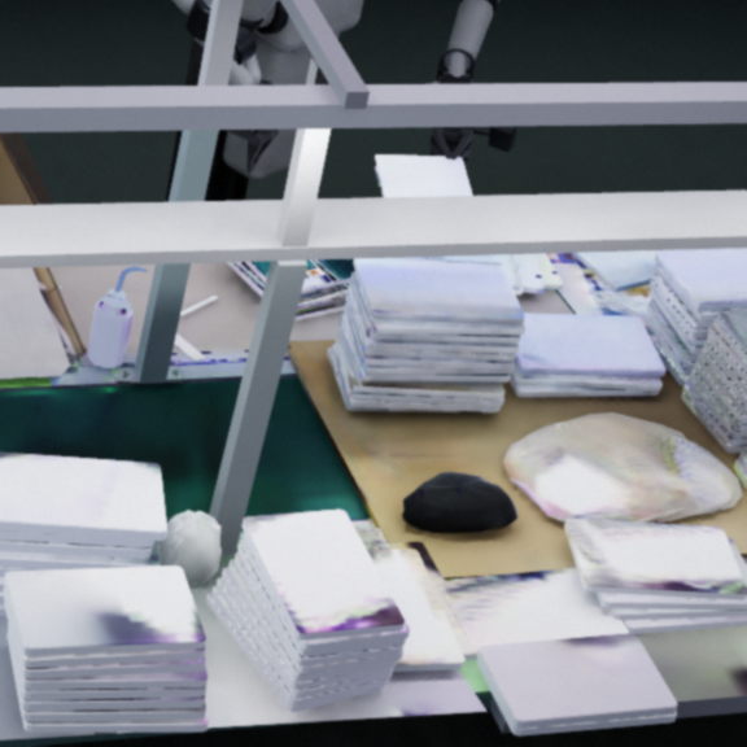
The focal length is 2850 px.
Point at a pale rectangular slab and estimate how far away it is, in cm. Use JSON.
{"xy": [397, 276], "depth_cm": 445.5}
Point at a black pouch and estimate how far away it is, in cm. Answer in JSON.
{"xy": [480, 505], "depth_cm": 420.2}
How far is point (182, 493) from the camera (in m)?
4.22
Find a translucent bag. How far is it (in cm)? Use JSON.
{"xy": [546, 459], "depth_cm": 436.6}
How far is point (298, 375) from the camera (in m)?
4.50
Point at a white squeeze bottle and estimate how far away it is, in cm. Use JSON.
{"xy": [105, 320], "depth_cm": 439.6}
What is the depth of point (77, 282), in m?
4.63
